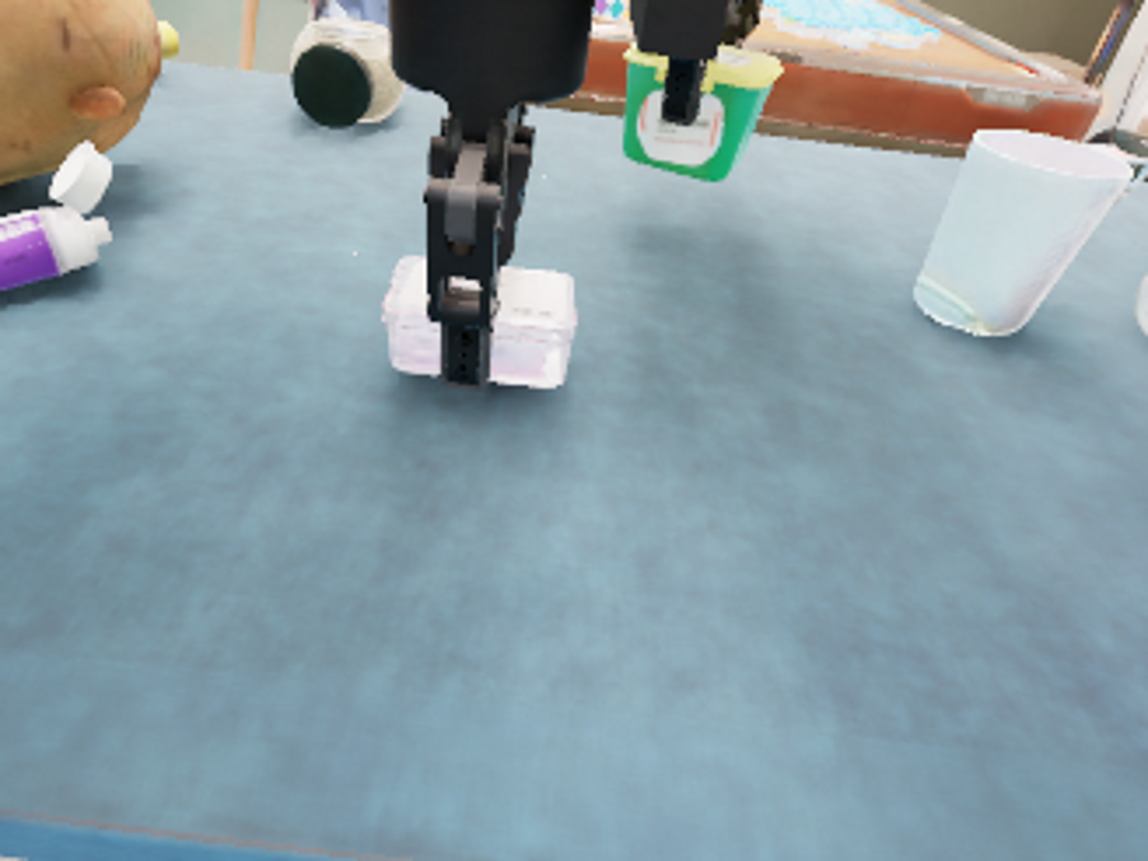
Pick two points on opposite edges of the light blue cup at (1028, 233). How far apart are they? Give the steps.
True span ~ 12.1 cm
Edge pixels: (989, 335), (1066, 140)
Apparent span = sqrt((1066 - 989)**2 + (335 - 140)**2) = 210 px
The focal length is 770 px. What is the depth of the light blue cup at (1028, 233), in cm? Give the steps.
Distance from the camera = focal length * true span / apparent span = 770 * 12.1 / 210 = 44.4 cm
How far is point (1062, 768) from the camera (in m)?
0.234
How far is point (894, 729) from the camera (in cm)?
23.9
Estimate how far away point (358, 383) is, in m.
0.358
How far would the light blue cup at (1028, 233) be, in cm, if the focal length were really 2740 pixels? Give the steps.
Distance from the camera = focal length * true span / apparent span = 2740 * 12.1 / 210 = 157.9 cm
